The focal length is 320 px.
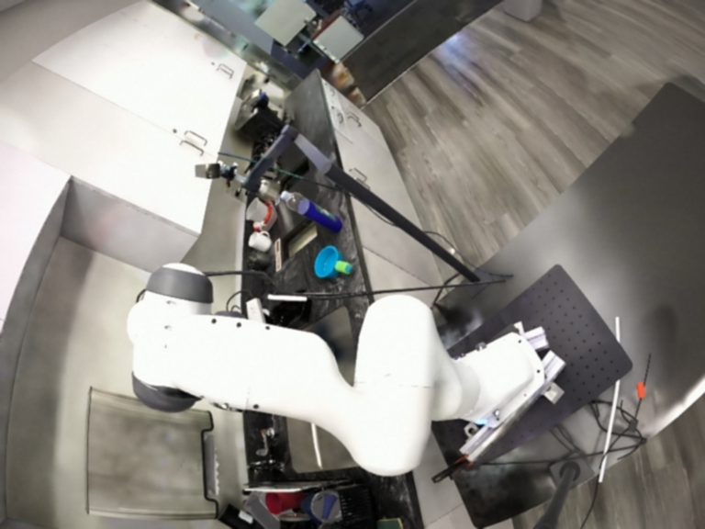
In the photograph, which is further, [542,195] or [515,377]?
[542,195]

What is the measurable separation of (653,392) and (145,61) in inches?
86.51

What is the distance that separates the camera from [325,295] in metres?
0.50

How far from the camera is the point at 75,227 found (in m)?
0.82

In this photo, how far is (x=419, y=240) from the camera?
0.60 m

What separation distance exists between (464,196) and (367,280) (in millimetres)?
1193

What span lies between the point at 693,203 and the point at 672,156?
14.1 centimetres

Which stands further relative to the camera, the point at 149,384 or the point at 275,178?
the point at 275,178

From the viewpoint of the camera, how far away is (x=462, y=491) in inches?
24.10

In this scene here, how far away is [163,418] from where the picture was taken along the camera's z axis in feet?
2.30

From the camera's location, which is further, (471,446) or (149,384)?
(471,446)

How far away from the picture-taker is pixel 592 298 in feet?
1.90

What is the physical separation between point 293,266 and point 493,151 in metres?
1.49

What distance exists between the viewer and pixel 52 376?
24.68 inches

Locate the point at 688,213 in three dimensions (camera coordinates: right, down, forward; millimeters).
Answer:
(774, -118, 442)

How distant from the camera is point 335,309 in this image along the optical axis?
1106 mm

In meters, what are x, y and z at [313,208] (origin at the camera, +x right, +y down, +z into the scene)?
(-0.139, -0.201, 1.125)
